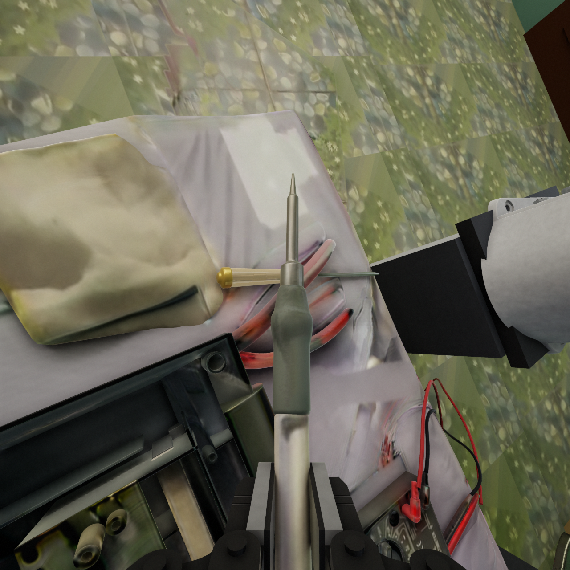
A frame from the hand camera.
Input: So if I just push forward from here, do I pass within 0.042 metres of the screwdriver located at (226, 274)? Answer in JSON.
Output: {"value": false}
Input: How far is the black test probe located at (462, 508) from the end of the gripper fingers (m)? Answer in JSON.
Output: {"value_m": 0.24}
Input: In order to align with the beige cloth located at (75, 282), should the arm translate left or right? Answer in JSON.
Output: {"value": "left"}
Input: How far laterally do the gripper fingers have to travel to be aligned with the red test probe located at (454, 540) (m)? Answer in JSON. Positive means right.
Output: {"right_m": 0.14}
